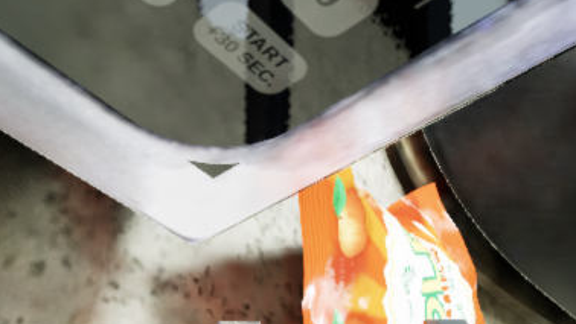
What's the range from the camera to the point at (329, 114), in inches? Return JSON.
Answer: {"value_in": 4.6}
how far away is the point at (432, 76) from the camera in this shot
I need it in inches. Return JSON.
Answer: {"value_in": 4.4}
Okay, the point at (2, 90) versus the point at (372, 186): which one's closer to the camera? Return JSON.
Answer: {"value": "point at (2, 90)"}
